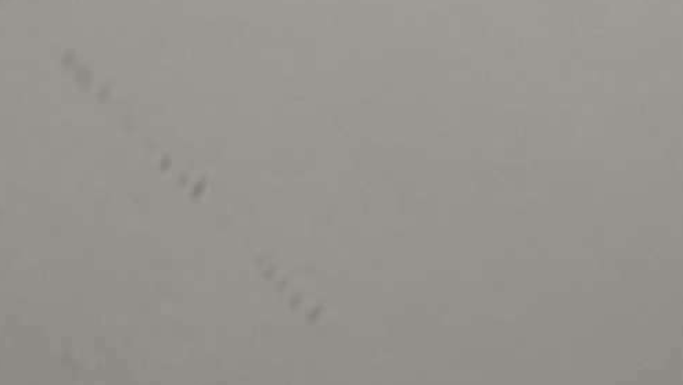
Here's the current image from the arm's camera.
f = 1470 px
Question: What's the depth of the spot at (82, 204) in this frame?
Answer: Approx. 297 mm

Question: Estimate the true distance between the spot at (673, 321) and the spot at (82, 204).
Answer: Approx. 118 mm

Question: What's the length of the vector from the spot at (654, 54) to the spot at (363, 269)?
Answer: Approx. 75 mm

